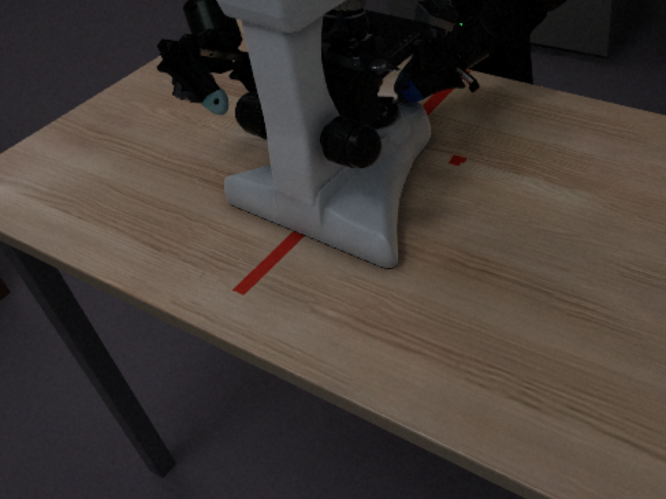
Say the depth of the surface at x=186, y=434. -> 165 centimetres
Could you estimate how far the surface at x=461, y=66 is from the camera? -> 94 centimetres
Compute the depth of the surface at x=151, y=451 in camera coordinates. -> 153 centimetres
